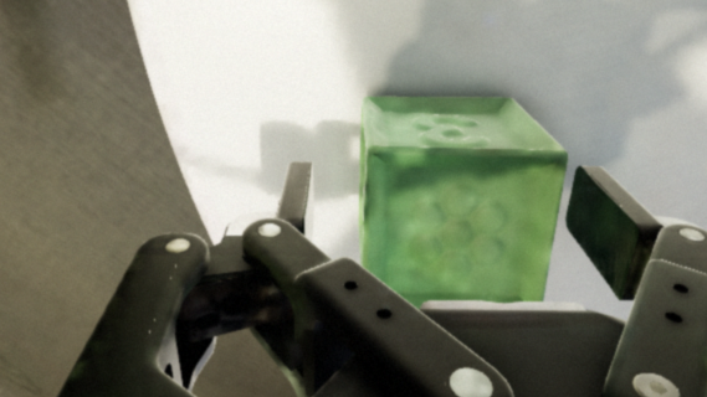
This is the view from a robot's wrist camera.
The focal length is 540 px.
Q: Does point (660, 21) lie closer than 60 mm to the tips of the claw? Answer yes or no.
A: No.
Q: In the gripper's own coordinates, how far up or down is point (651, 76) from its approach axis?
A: 26 mm up.
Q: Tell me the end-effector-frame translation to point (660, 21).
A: 77 mm right / 45 mm up / 29 mm forward.
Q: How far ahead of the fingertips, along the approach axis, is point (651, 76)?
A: 28 mm.
